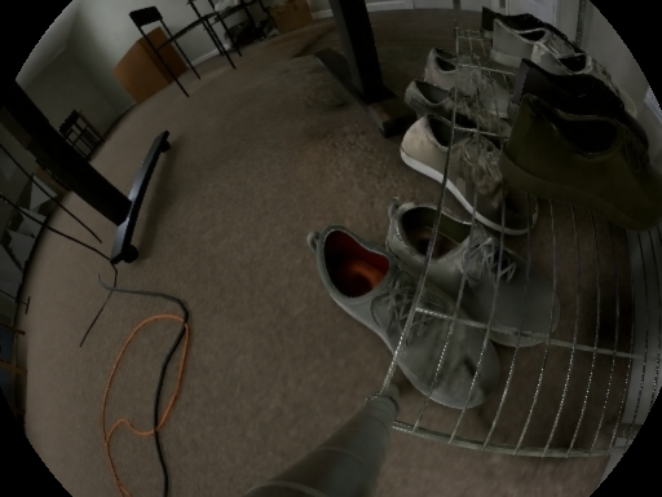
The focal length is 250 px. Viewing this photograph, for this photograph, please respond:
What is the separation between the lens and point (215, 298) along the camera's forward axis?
0.428 meters

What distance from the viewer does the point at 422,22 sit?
0.937 meters

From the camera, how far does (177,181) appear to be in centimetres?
69.1

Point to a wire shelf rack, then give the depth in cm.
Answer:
(362,444), 5.7 cm

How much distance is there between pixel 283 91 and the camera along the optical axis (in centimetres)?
77.0

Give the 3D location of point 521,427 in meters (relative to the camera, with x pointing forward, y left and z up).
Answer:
(0.196, -0.254, -0.239)

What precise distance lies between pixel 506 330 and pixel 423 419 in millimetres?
183

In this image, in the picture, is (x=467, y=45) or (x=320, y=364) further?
(x=467, y=45)

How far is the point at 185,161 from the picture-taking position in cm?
74.6

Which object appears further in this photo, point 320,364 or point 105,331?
point 105,331

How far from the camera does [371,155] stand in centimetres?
48.0

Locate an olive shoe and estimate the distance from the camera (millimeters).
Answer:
[541,140], 143 millimeters

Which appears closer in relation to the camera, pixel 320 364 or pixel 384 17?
pixel 320 364

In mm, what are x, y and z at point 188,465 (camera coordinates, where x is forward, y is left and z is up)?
(279, 268, -406)

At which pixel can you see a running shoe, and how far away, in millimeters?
[392, 290], 243 millimeters

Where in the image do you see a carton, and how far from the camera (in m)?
[298,11], 1.290 m

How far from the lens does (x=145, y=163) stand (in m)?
0.722

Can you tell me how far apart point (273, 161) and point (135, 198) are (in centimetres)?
48.8

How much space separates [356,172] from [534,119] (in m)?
0.356

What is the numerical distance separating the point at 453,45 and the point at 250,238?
1089mm

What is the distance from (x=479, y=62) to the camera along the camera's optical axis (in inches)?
17.43
